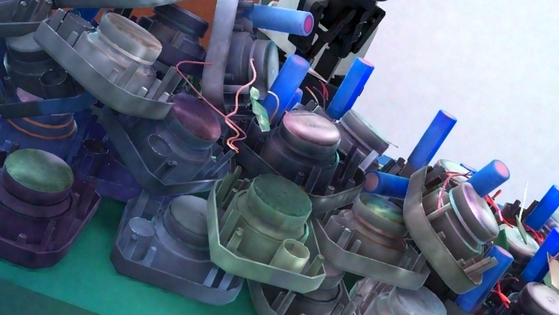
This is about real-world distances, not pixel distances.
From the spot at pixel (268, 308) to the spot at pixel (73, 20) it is 10.5 in.
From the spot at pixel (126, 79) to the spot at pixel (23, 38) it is 4.9 in.
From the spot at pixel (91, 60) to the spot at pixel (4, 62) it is 4.4 in.
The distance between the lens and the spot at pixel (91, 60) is 22.8 in.
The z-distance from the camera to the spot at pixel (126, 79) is 22.3 in.
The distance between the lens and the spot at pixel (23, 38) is 24.9 in.
